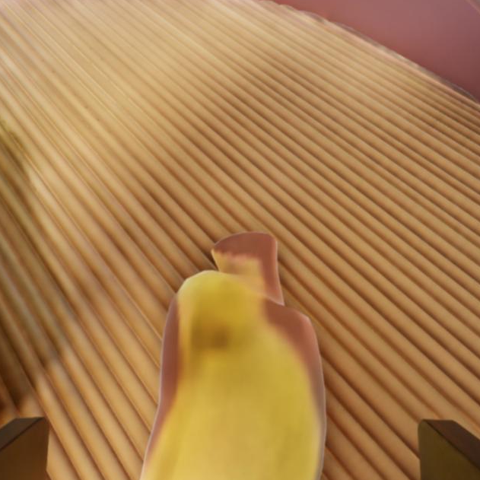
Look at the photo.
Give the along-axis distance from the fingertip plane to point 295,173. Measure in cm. 9.8 cm
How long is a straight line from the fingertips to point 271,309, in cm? 4.3 cm
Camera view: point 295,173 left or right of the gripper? right
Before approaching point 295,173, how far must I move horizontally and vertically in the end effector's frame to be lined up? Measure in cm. 2.9 cm to the right, 8.3 cm up
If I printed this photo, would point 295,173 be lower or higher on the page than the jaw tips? higher
